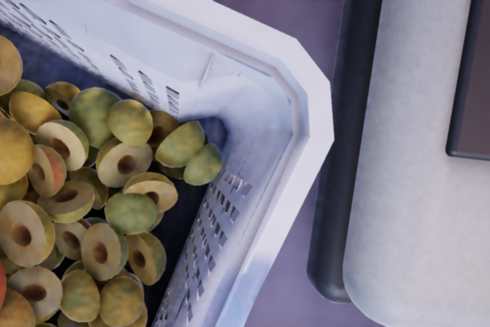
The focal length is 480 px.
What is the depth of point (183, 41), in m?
0.23
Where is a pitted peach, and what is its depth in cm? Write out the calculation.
Location: (30, 247)
Edge pixels: (10, 201), (40, 262)
Size in pixels = √((40 − 10)² + (262 − 201)²) = 68 px
Actual size ≈ 5.5 cm
Distance = focal length × actual size / size in pixels = 480 × 5.5 / 68 = 38.8 cm
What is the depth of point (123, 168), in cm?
44.0
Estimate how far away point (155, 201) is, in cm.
42.6
